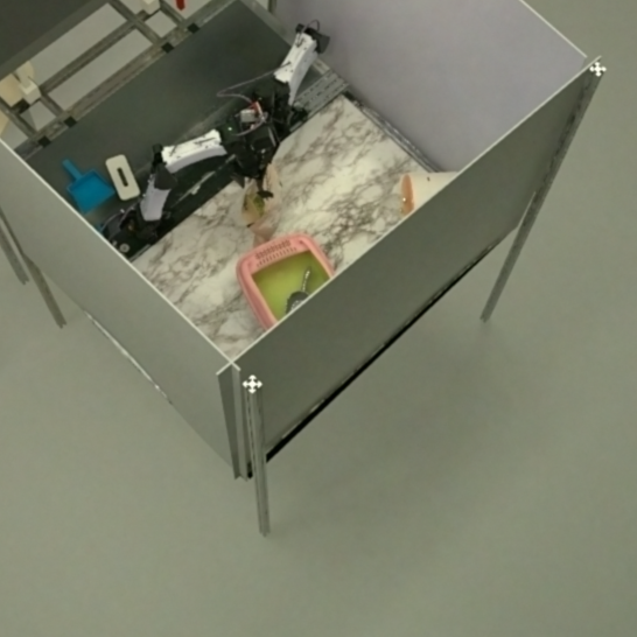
depth reading for the blue dustpan at (91, 190) (metres) = 3.7
the surface at (172, 210) range from camera (metres) = 3.6
Distance (the surface at (205, 20), the blue dustpan at (91, 190)) (metres) = 0.8
measured depth of the surface at (328, 350) (metres) = 3.0
the surface at (205, 20) rearward offset from the surface at (292, 337) (metres) = 1.3
depth at the surface at (579, 51) (metres) = 2.8
the surface at (208, 371) range from camera (metres) = 2.7
